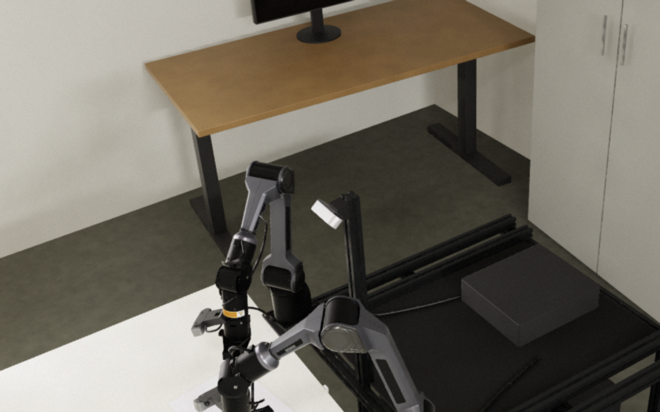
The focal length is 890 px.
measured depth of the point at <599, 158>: 10.6 feet
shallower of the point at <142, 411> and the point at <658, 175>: the point at <142, 411>
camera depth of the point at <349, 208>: 6.0 feet
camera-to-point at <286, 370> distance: 7.0 feet
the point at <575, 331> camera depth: 7.2 feet
